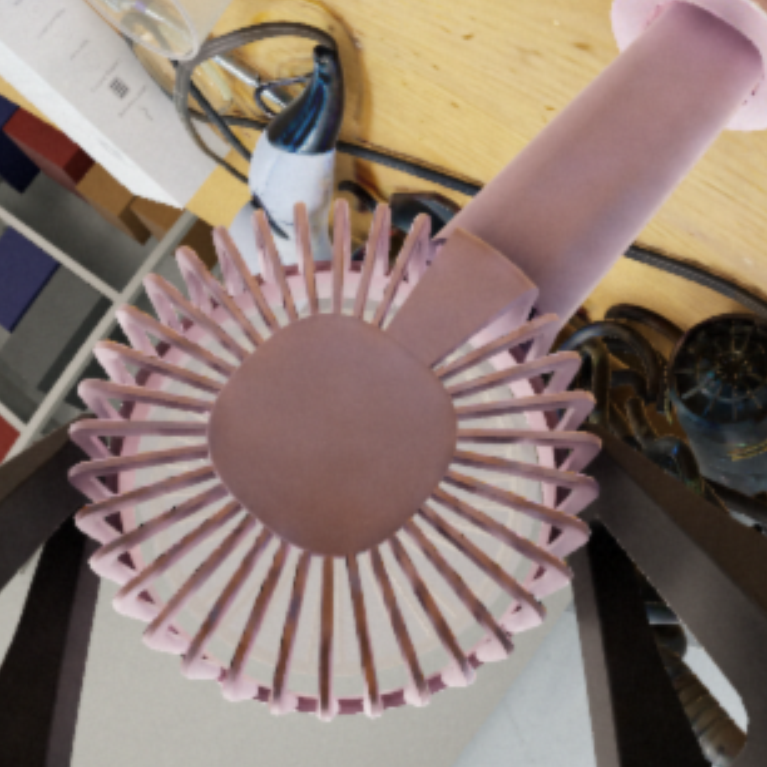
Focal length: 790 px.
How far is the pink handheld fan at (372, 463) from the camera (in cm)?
9.8
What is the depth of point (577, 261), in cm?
11.0
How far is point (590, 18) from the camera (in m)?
0.172
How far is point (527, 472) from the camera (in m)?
0.092
